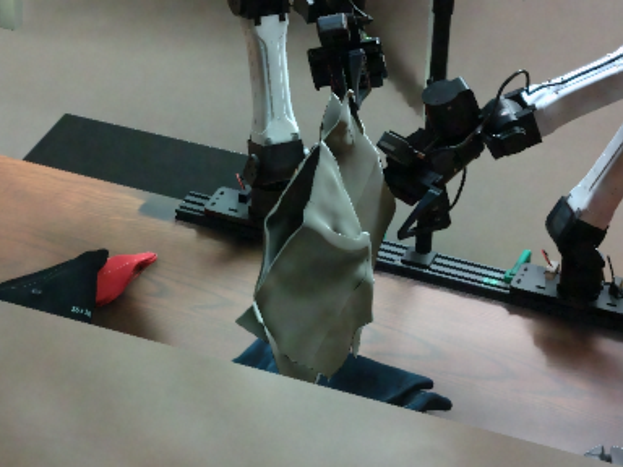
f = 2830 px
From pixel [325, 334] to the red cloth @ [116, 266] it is 0.65 meters.
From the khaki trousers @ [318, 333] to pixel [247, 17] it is 0.69 meters.
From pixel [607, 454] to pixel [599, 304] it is 0.33 meters.
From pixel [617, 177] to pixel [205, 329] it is 0.64 meters.
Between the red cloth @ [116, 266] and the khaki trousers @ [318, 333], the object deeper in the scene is the red cloth.
